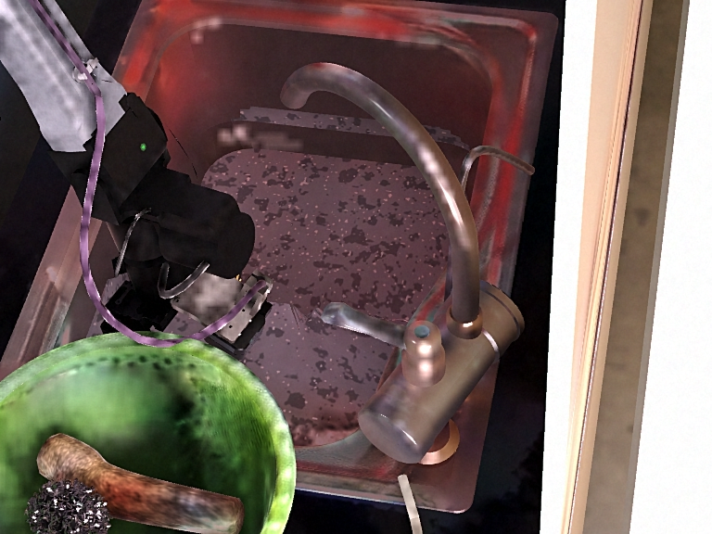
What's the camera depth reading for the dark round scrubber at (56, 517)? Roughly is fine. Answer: 1.3 metres
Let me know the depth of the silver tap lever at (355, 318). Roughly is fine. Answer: 1.2 metres
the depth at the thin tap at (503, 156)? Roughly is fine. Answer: 1.3 metres
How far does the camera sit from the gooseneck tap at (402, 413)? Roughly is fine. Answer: 1.3 metres
